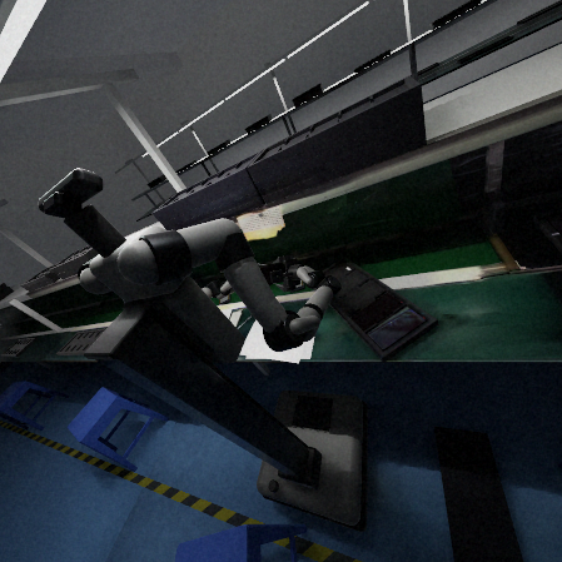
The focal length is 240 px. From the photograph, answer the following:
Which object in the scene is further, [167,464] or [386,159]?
[167,464]

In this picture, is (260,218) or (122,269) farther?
(260,218)

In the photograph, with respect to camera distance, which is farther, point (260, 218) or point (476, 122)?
point (260, 218)

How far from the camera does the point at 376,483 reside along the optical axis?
1.08 metres

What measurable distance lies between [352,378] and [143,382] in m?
1.26

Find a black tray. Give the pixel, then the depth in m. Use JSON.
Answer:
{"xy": [349, 278], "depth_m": 0.997}

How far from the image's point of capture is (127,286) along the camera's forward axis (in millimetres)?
534

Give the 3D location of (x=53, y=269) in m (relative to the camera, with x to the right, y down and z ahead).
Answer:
(-1.489, -0.078, 1.548)

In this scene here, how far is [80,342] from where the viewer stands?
1.82 m

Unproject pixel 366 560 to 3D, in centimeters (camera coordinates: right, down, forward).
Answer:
(33.0, 108.6, 93.7)

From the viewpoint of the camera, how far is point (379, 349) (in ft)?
2.34

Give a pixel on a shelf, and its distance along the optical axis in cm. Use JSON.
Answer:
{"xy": [449, 133], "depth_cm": 59.4}

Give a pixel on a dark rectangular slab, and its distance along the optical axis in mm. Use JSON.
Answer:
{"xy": [480, 537], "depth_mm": 830}

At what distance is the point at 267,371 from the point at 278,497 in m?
0.76

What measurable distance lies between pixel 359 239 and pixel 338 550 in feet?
4.40

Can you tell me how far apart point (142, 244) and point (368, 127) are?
605 millimetres

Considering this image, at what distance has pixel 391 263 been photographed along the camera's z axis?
101.0cm

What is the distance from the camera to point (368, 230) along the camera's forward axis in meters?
1.16

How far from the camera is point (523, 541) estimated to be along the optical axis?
81.5 centimetres

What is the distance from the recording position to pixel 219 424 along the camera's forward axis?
63.8cm
